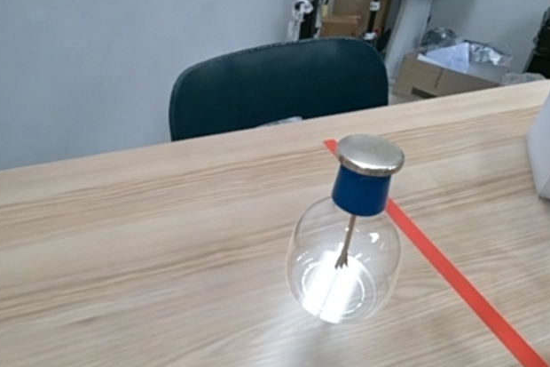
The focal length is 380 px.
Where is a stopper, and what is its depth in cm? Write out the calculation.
Pixel: (365, 152)
Endpoints: (350, 214), (376, 136)
Span in the image = √((376 − 350)² + (214 − 136)²) = 82 px
Physical span ≈ 6.2 cm
Depth = focal length × physical span / span in the image = 380 × 6.2 / 82 = 28.7 cm
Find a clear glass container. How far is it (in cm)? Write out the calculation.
Pixel: (341, 272)
Endpoints: (288, 248), (397, 277)
Span in the image = √((397 − 288)² + (277 − 248)²) = 113 px
Physical span ≈ 8.9 cm
Depth = focal length × physical span / span in the image = 380 × 8.9 / 113 = 29.9 cm
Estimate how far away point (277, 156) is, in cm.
53.0
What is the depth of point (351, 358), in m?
0.310
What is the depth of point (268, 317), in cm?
33.8
